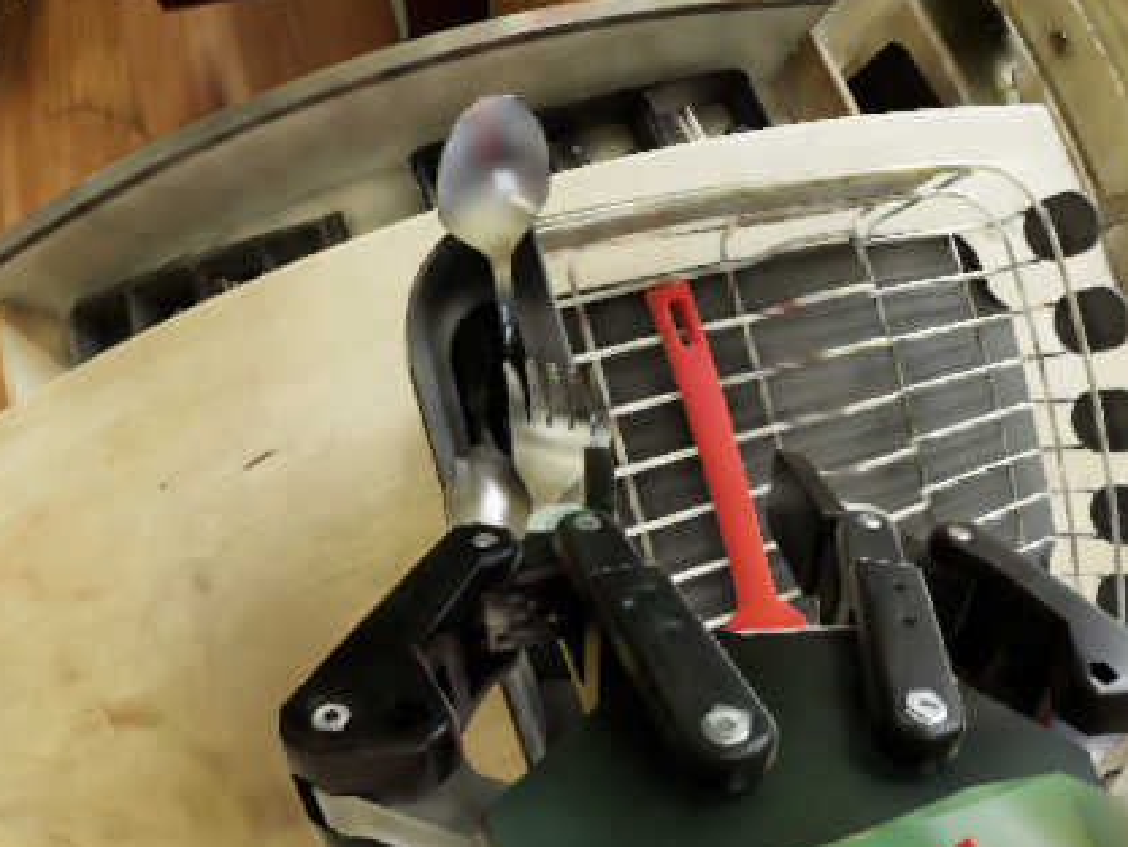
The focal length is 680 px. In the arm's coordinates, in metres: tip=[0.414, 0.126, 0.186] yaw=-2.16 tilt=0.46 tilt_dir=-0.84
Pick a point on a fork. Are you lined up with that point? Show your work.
Fork: at (534, 453)
Where the gripper would land: (589, 479)
Gap right in the image ~ -0.035 m
Gap up in the image ~ 0.009 m
Image right, in the arm's axes = (cos(yaw), sin(yaw)) = (cos(-2.16), sin(-2.16)) = (-0.556, -0.831)
Image up, in the arm's axes = (-sin(yaw), cos(yaw)) = (0.831, -0.556)
Move = gap right * image right + gap up * image up = -0.035 * (-0.556, -0.831) + 0.009 * (0.831, -0.556) = (0.027, 0.024) m
Goal = tip + move = (0.414, 0.126) + (0.027, 0.024) = (0.441, 0.150) m
Distance to move = sqrt(0.027**2 + 0.024**2) = 0.036 m
Lined up (within 0.02 m)? 0.036 >= 0.02, so no
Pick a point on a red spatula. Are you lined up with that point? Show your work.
Red spatula: at (772, 610)
Where the gripper would land: (589, 479)
Gap right in the image ~ 0.097 m
Gap up in the image ~ -0.069 m
Image right, in the arm's axes = (cos(yaw), sin(yaw)) = (cos(-2.16), sin(-2.16)) = (-0.556, -0.831)
Image up, in the arm's axes = (-sin(yaw), cos(yaw)) = (0.831, -0.556)
Move = gap right * image right + gap up * image up = 0.097 * (-0.556, -0.831) + (-0.069) * (0.831, -0.556) = (-0.111, -0.042) m
Goal = tip + move = (0.414, 0.126) + (-0.111, -0.042) = (0.303, 0.084) m
Distance to move = sqrt((-0.111)**2 + (-0.042)**2) = 0.119 m
Lined up (within 0.02 m)? 0.119 >= 0.02, so no
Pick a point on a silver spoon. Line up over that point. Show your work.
Silver spoon: at (496, 171)
Where the gripper would land: (589, 479)
Gap right in the image ~ -0.050 m
Gap up in the image ~ 0.106 m
Image right, in the arm's axes = (cos(yaw), sin(yaw)) = (cos(-2.16), sin(-2.16)) = (-0.556, -0.831)
Image up, in the arm's axes = (-sin(yaw), cos(yaw)) = (0.831, -0.556)
Move = gap right * image right + gap up * image up = -0.050 * (-0.556, -0.831) + 0.106 * (0.831, -0.556) = (0.116, -0.017) m
Goal = tip + move = (0.414, 0.126) + (0.116, -0.017) = (0.530, 0.109) m
Distance to move = sqrt(0.116**2 + (-0.017)**2) = 0.117 m
Lined up already (within 0.02 m)? 0.117 >= 0.02, so no
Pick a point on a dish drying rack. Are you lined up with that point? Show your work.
Dish drying rack: at (1056, 239)
Where the gripper would land: (589, 479)
Gap right in the image ~ 0.258 m
Gap up in the image ~ 0.141 m
Image right, in the arm's axes = (cos(yaw), sin(yaw)) = (cos(-2.16), sin(-2.16)) = (-0.556, -0.831)
Image up, in the arm's axes = (-sin(yaw), cos(yaw)) = (0.831, -0.556)
Move = gap right * image right + gap up * image up = 0.258 * (-0.556, -0.831) + 0.141 * (0.831, -0.556) = (-0.026, -0.293) m
Goal = tip + move = (0.414, 0.126) + (-0.026, -0.293) = (0.388, -0.167) m
Distance to move = sqrt((-0.026)**2 + (-0.293)**2) = 0.294 m
Lined up (within 0.02 m)? 0.294 >= 0.02, so no
